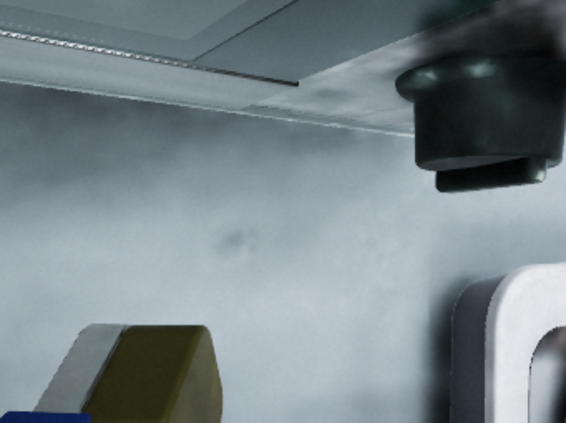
1. From this vantage point, how far off is the spot at 39,299?
a) 17.6cm
b) 12.1cm
a
2. What's the depth to the spot at 200,320?
a) 19.3cm
b) 4.5cm
c) 11.9cm
d) 7.4cm
a
3. How far away from the viewer does the spot at 140,224 sit?
a) 18.6cm
b) 33.1cm
c) 105.5cm
d) 59.1cm
a
4. Now find how far the spot at 556,30 is from the spot at 140,224.
a) 6.4cm
b) 11.6cm
c) 20.9cm
d) 3.6cm
b
5. Is the spot at 556,30 nearer the camera than the spot at 249,287, or is it the reverse?
a) the spot at 556,30
b) the spot at 249,287
a
6. Which is closer: the spot at 321,267, the spot at 9,70?
a) the spot at 9,70
b) the spot at 321,267
a
7. Quick check: how far is the spot at 249,287 from the spot at 321,267, in centimetres?
2.3cm.
8. Estimate the distance that separates the spot at 39,299 and the spot at 200,320.
a) 4.0cm
b) 5.7cm
a
